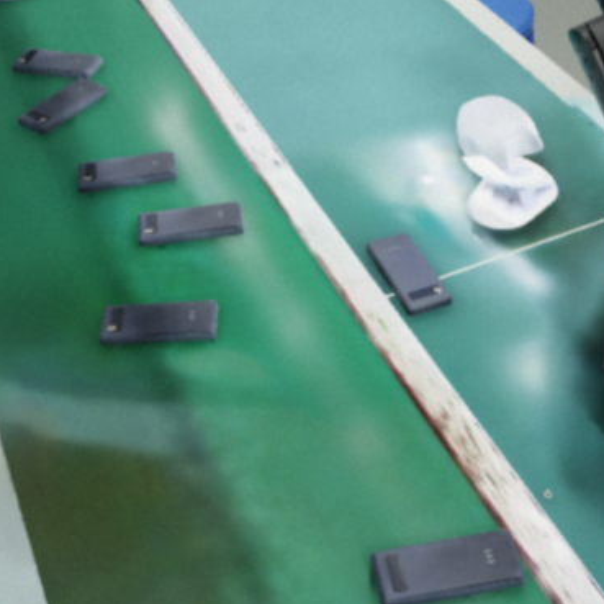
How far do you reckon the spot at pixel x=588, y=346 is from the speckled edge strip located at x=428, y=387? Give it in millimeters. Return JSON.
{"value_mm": 162}
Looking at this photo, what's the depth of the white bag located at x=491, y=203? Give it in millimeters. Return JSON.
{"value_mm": 1058}
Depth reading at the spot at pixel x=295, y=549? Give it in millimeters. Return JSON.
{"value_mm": 831}
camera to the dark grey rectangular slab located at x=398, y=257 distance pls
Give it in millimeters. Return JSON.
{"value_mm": 1062}
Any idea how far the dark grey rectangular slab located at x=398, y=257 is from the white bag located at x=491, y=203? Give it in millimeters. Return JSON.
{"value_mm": 110}
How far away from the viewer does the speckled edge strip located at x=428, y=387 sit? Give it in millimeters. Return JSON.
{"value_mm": 943}
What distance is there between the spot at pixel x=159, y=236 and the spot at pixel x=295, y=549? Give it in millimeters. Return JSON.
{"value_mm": 420}
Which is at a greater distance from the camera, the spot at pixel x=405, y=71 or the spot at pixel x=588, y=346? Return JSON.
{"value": "spot at pixel x=405, y=71"}
